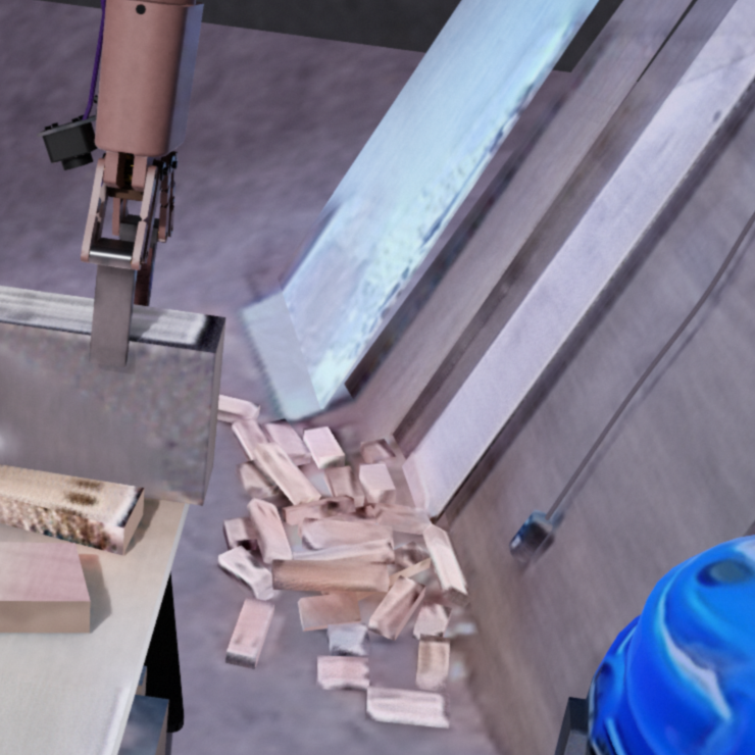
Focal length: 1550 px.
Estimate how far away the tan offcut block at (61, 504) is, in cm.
89.6
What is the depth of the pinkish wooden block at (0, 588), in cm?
86.9
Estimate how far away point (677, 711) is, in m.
1.272
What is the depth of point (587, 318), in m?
2.181
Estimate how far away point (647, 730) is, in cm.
131.2
